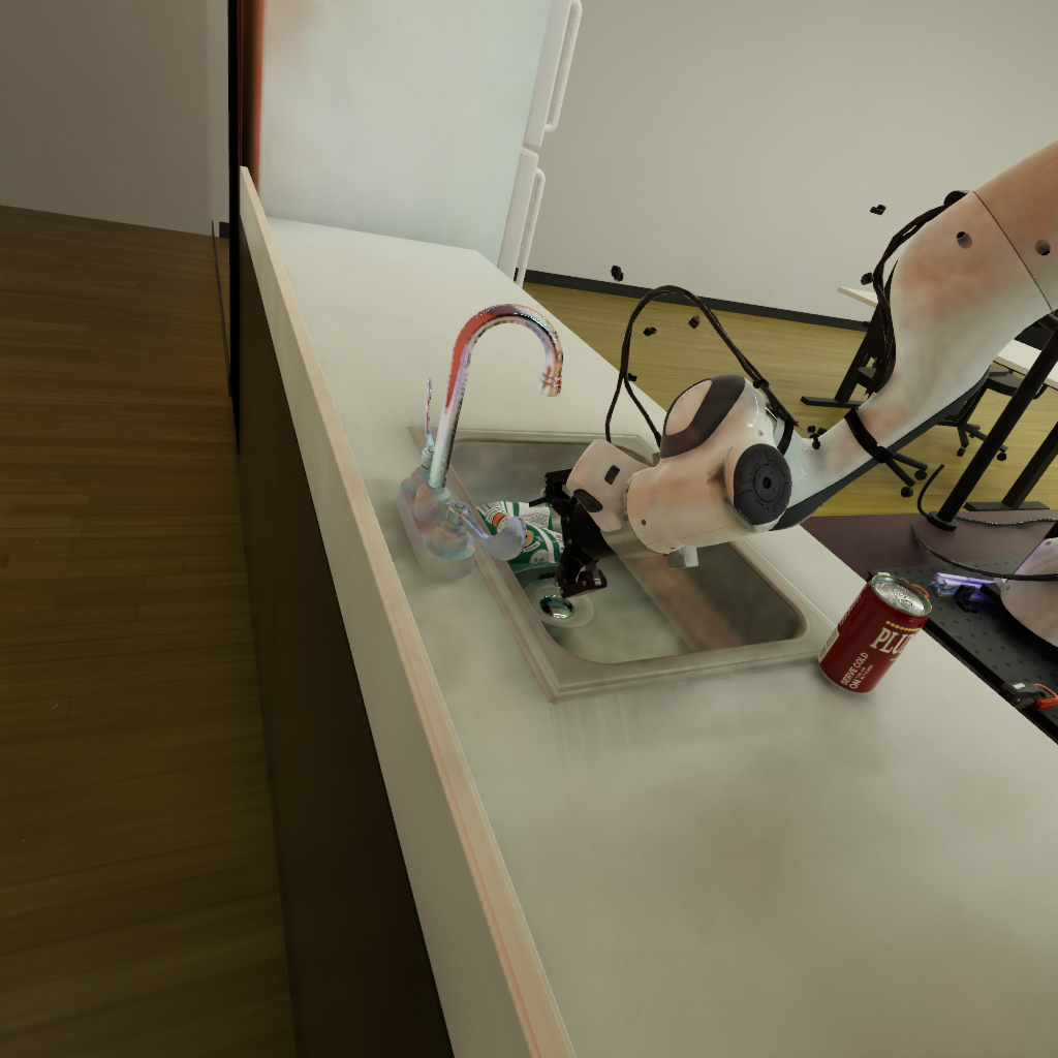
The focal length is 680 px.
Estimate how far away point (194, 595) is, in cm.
174.5
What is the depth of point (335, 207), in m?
1.745
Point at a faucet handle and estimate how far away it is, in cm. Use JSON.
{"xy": [512, 528], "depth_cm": 55.5}
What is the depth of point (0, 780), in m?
1.243
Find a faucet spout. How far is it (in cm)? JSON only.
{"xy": [456, 377], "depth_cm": 59.8}
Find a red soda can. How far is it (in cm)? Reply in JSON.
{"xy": [868, 635], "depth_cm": 59.9}
